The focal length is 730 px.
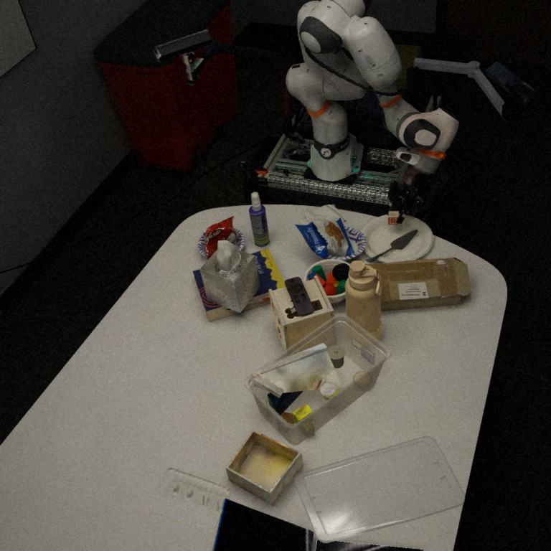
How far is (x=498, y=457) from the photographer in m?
2.545

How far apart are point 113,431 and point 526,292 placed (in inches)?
76.16

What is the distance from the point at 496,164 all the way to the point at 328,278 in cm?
193.9

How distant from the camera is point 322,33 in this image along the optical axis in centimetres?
184.5

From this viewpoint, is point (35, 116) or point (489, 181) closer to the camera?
point (35, 116)

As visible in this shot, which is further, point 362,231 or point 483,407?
point 362,231

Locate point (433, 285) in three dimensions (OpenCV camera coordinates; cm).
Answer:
(44.0, 2.9, 201.8)

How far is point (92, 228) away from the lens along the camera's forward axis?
12.119ft

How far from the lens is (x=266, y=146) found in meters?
2.630

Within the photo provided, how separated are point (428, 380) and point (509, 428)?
0.920m

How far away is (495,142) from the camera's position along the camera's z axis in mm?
3829

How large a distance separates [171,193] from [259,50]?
1.558 meters

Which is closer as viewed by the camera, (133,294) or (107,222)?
(133,294)

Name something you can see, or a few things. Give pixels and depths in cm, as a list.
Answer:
- blue snack bag [326, 234]: 219.4 cm
- long brown cardboard box [422, 288]: 201.9 cm
- small wooden container [275, 470]: 173.1 cm
- clear plastic bin lid [422, 463]: 169.7 cm
- silver tissue box [225, 295]: 202.5 cm

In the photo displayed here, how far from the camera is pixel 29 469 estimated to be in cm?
181.4

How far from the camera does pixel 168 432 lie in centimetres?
184.5

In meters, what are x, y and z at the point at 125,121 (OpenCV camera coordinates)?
(-0.755, -0.777, 3.664)

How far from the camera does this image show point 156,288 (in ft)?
7.284
